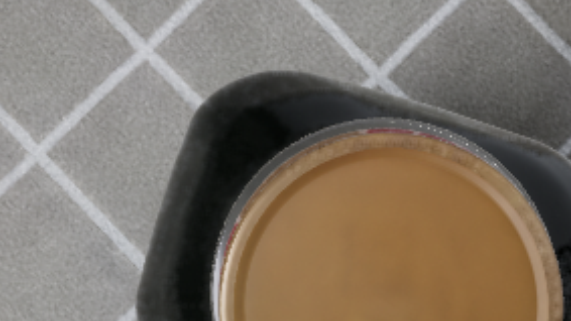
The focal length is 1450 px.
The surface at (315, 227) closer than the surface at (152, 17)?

Yes.

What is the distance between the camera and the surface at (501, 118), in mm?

376

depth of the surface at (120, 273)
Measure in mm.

378

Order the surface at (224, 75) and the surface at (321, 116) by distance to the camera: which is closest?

surface at (321, 116)

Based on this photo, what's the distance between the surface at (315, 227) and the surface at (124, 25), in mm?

254

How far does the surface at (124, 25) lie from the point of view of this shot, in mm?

380

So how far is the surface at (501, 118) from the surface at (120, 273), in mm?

107

